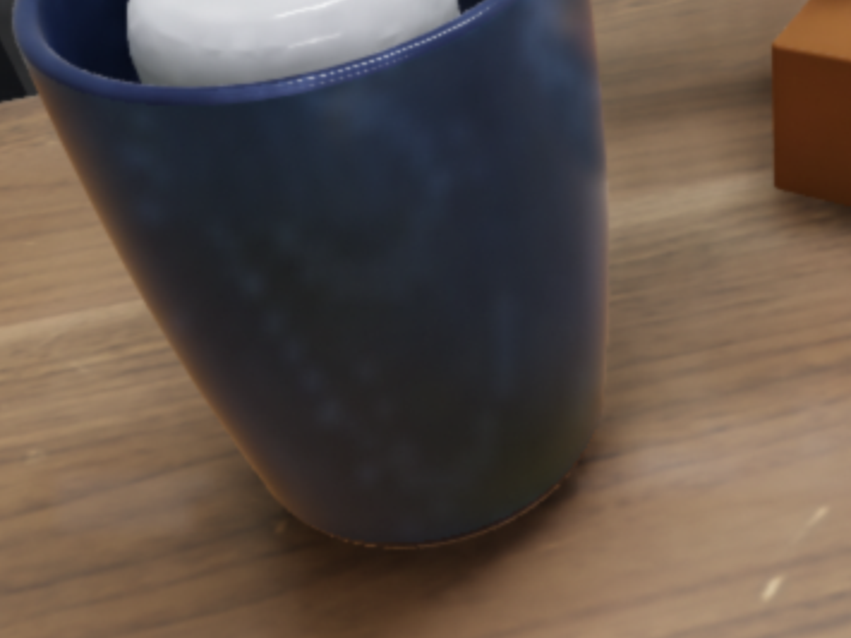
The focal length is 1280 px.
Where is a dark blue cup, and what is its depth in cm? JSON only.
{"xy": [305, 224], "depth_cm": 17.0}
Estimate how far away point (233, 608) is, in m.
0.235
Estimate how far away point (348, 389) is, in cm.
19.4
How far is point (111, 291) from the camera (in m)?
0.307
